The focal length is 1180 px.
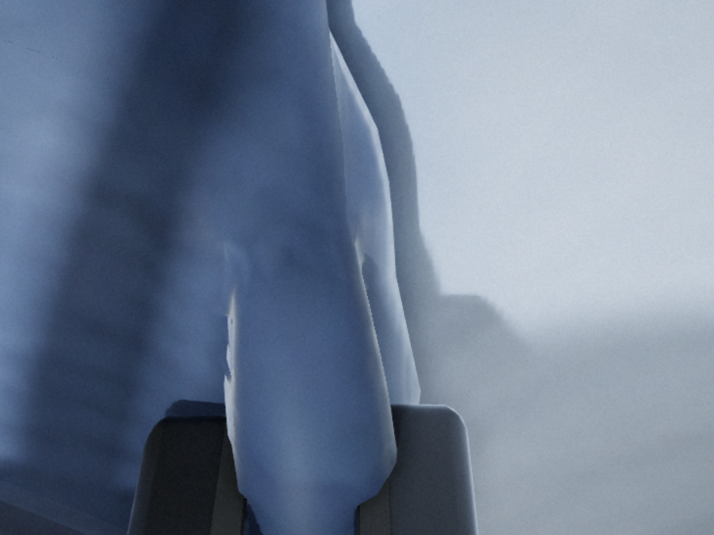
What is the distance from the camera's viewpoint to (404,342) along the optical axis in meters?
0.082

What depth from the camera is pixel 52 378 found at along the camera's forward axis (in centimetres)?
7.9

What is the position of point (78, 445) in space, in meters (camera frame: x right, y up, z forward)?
(-0.019, -0.012, 0.082)

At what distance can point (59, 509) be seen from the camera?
0.086 metres

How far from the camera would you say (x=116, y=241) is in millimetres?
72

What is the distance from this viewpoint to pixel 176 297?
74 millimetres

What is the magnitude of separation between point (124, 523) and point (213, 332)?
0.020 meters

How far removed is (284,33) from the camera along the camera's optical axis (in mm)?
70

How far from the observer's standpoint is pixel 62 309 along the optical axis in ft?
0.248

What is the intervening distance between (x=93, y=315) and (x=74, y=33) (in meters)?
0.018

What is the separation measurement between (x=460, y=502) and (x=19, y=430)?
0.108ft

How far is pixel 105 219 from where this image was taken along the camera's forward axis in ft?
0.235

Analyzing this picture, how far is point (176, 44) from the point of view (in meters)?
0.069

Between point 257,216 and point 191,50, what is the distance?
1.0 cm

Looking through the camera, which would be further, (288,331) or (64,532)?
(64,532)

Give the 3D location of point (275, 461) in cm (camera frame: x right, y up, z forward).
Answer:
(-0.5, -1.1, 6.6)

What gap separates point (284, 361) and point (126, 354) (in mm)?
15

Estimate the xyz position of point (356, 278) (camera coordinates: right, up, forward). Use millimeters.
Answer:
(0, -1, 71)
